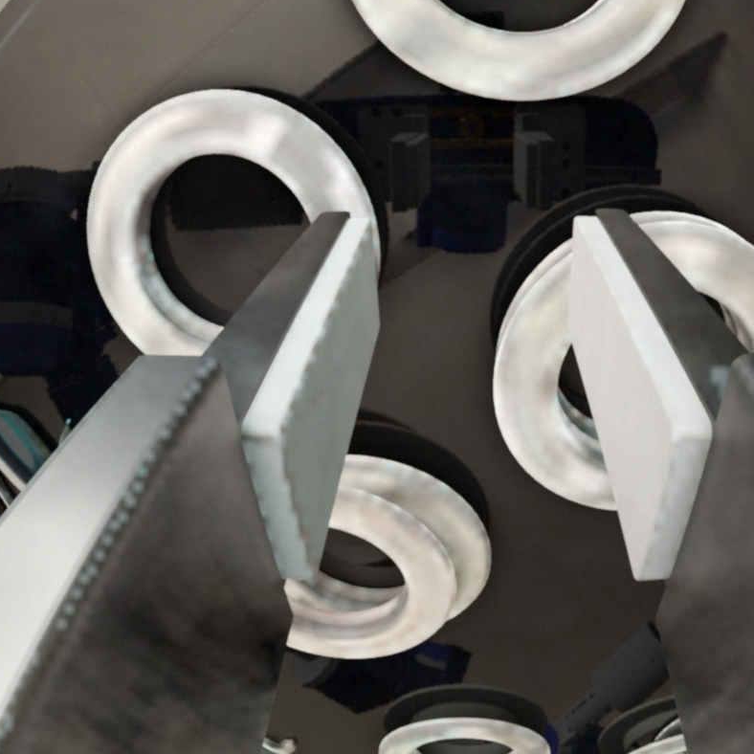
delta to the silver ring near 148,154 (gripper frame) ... Left: 0.064 metres, up: 0.013 metres, forward: 0.029 metres
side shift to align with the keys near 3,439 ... Left: 0.138 metres
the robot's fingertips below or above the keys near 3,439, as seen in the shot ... Above
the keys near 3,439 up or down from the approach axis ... Down
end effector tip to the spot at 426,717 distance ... 0.190 metres
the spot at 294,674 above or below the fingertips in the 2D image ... Below
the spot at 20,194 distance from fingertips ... 0.115 metres
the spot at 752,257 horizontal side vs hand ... Right
